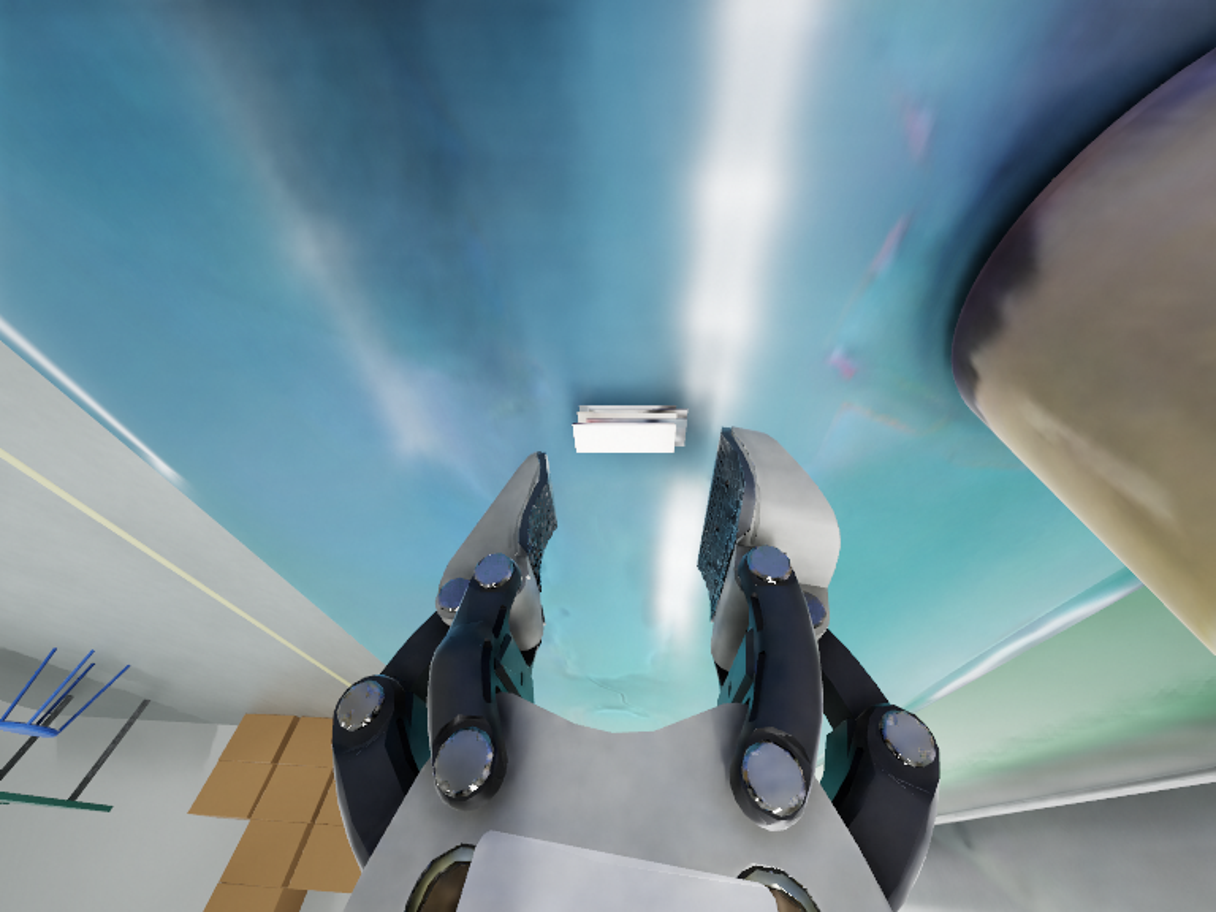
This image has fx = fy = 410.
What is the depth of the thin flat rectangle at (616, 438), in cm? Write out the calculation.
True size ≈ 3.3 cm
Endpoints: (575, 438), (674, 438)
Size in pixels = 674 - 575 = 99 px
Distance from the camera = focal length * true size / size in pixels = 410 * 3.3 / 99 = 13.7 cm
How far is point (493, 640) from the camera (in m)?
0.07
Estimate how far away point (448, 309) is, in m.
0.12
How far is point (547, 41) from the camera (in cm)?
8.1
